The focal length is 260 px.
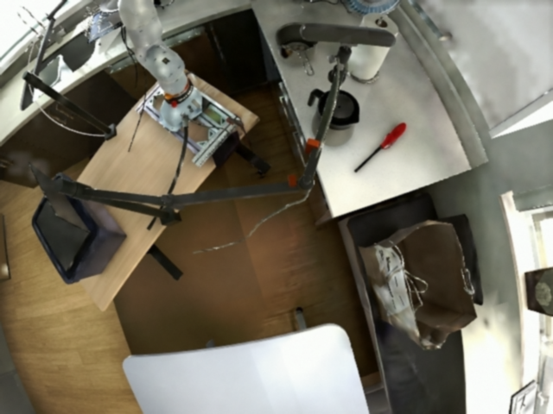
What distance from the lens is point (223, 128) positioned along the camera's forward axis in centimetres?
109.6

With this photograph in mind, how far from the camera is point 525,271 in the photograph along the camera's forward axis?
0.643 m

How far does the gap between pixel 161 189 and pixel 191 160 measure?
0.189 m

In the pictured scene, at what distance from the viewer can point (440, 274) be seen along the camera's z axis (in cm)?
91.7

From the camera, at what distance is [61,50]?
117.8cm

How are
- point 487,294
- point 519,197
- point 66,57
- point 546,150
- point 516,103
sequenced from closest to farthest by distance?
point 516,103 < point 546,150 < point 519,197 < point 487,294 < point 66,57

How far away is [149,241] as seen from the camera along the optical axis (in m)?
1.074

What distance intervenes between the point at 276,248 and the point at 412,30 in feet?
5.008

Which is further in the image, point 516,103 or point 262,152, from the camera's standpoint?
point 262,152

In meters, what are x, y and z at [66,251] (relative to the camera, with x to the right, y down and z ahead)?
(-0.862, 0.183, 0.836)

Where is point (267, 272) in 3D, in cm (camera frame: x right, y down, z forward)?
(-6.2, 45.2, 176.5)

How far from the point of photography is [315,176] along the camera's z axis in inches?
43.88

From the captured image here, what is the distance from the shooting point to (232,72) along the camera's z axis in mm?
1586

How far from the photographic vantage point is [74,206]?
0.879 metres

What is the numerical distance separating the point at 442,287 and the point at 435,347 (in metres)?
0.300

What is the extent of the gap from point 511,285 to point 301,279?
1.284 metres

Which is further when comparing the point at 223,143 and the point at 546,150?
the point at 223,143
